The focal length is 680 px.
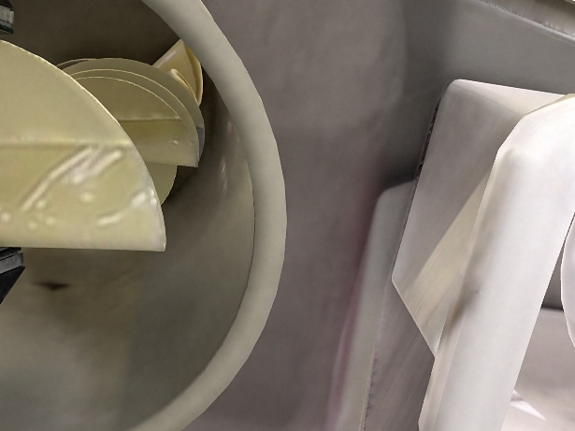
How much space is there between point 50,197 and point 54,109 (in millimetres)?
19

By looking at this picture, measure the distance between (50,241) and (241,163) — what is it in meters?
0.154

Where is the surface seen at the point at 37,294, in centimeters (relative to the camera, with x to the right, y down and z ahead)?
(-13.2, 4.2, 36.0)

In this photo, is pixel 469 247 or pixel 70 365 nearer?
pixel 469 247

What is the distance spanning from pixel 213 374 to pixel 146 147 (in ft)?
0.507

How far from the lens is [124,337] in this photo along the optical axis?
311 millimetres

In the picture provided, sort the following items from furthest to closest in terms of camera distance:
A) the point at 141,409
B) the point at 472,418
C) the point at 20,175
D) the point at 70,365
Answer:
1. the point at 70,365
2. the point at 472,418
3. the point at 141,409
4. the point at 20,175

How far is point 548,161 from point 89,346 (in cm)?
21.3

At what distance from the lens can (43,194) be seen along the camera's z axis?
0.482 ft

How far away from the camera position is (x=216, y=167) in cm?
39.6

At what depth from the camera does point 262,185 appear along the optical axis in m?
0.211

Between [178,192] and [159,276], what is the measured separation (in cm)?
8.1

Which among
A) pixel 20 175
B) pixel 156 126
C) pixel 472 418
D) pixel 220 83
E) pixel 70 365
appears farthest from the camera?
pixel 156 126

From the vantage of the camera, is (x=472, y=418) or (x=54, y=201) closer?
(x=54, y=201)

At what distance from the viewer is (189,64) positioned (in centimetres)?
38.7

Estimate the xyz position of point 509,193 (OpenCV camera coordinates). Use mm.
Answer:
(81, -8, 248)

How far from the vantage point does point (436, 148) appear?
1.337 ft

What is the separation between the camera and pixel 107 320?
0.332m

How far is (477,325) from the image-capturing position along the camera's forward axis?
264 millimetres

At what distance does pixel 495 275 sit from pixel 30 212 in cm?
17.5

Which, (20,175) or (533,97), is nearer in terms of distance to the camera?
(20,175)

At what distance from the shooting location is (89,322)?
0.335 metres

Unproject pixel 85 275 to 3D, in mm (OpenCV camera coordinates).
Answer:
(-114, 34, 384)
